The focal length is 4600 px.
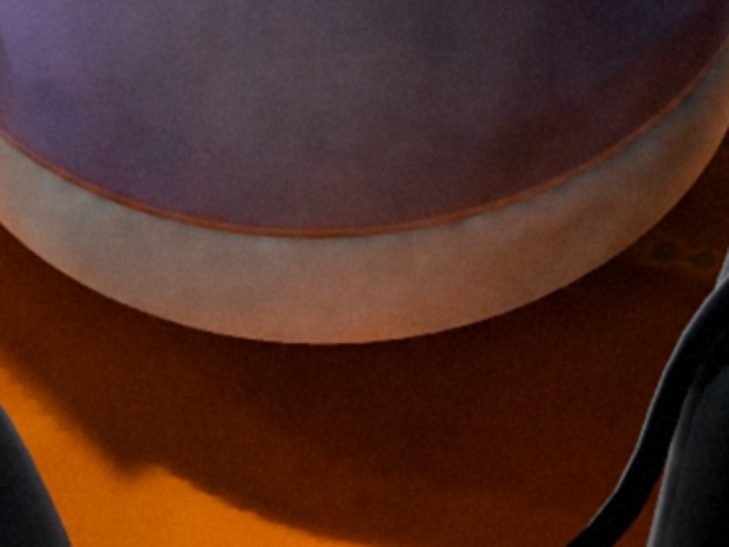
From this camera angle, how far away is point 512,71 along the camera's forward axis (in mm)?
407

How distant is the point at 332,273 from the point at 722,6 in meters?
0.044

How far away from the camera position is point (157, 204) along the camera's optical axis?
0.419 m

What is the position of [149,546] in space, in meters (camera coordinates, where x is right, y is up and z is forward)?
(-0.020, -0.026, 0.440)

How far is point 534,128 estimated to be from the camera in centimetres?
41.3

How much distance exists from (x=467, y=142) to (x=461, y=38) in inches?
0.50

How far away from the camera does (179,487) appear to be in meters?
0.445

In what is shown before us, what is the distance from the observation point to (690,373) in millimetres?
348

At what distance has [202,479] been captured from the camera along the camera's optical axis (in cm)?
44.5

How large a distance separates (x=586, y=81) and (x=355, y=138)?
0.022m

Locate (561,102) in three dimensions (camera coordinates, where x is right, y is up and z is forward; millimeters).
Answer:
(18, 15, 413)

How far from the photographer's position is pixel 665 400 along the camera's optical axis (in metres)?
0.348

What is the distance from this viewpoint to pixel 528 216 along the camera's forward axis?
423 mm

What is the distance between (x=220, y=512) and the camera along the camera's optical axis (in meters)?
0.442

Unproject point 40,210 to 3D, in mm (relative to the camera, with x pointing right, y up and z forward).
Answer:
(-30, 6, 431)
